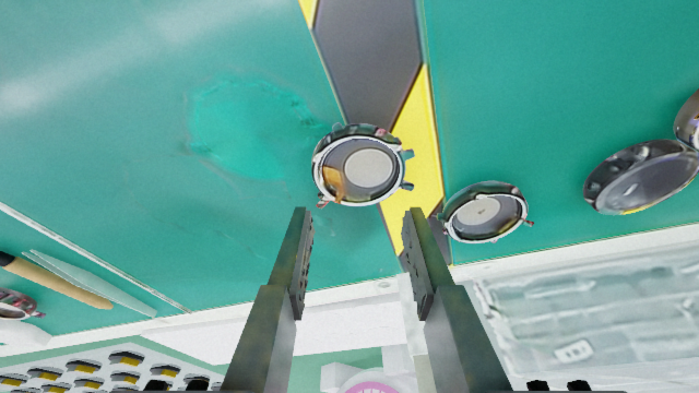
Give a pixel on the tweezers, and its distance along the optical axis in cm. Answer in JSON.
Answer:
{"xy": [72, 274], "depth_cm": 20.2}

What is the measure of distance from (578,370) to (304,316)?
21.4 centimetres

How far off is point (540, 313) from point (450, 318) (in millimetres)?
187

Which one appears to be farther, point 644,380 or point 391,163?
point 644,380

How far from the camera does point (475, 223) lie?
0.569 feet

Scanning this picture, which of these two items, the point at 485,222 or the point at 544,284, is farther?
the point at 544,284

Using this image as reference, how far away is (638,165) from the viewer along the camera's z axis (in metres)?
0.133

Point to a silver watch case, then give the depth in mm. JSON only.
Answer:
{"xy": [368, 174], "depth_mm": 143}

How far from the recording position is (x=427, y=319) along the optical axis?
3.31 inches

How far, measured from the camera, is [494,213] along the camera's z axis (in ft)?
0.548

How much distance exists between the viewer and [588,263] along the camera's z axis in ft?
0.700

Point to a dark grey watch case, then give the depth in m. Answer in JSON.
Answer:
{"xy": [622, 179], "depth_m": 0.140}

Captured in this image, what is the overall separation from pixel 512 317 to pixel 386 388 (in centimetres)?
21.5

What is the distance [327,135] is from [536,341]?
8.04 inches

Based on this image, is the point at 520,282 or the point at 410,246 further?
the point at 520,282

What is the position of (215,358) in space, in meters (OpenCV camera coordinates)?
(-0.176, 0.214, 0.353)

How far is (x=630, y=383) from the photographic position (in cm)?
20.9

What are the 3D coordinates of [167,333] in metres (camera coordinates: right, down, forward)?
(-0.196, 0.148, 0.289)

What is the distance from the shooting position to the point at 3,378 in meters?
0.407

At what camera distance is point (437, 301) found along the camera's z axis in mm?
75
